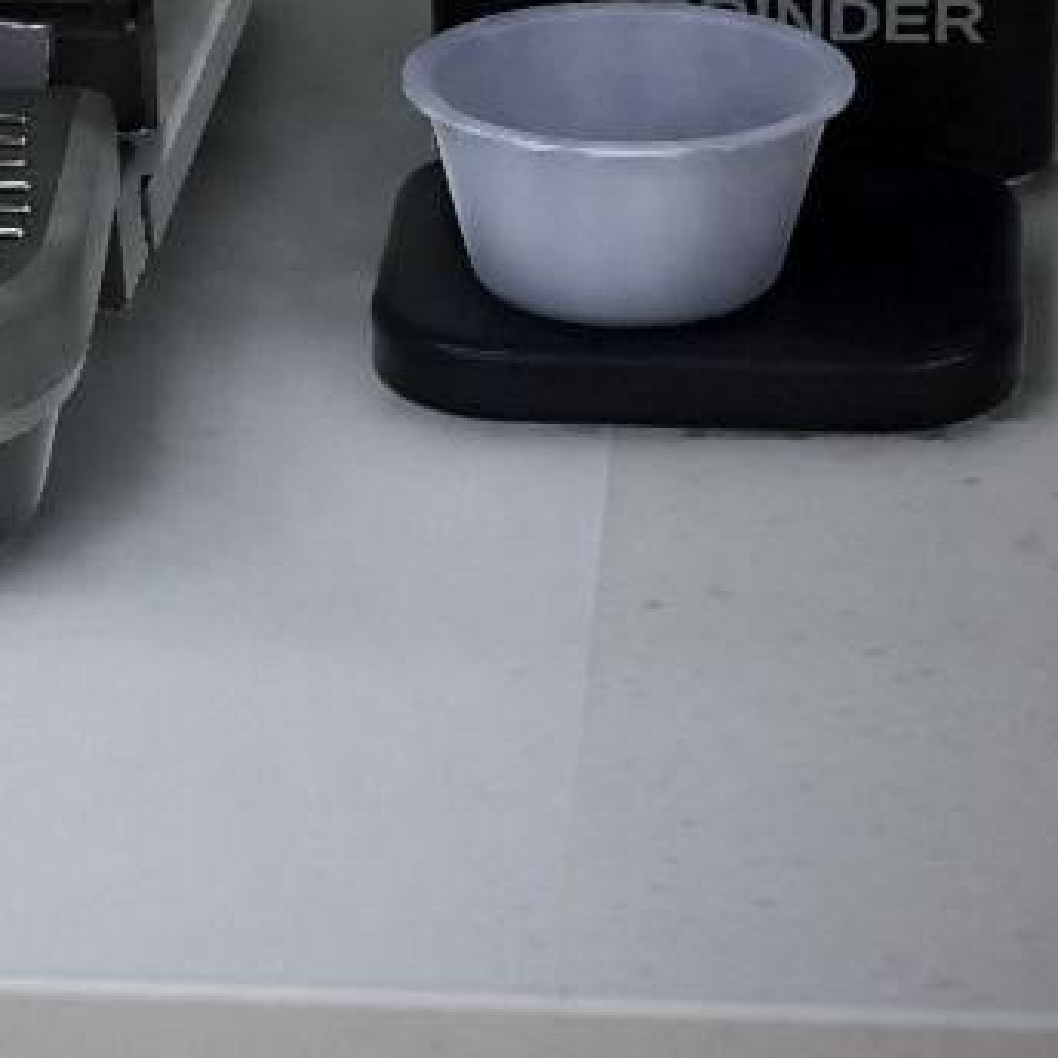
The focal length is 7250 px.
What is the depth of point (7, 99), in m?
1.25
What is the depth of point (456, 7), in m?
1.33
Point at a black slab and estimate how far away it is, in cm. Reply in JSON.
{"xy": [930, 253], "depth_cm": 126.1}
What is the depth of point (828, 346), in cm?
122.1
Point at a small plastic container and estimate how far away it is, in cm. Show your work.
Location: (542, 109)
Edges: (442, 163), (815, 163)
Size in the image = 815 - 442 = 373 px
Real size ≈ 6.3 cm
Distance from the camera = focal length · real size / size in the image = 7250 · 6.3 / 373 = 122.5 cm
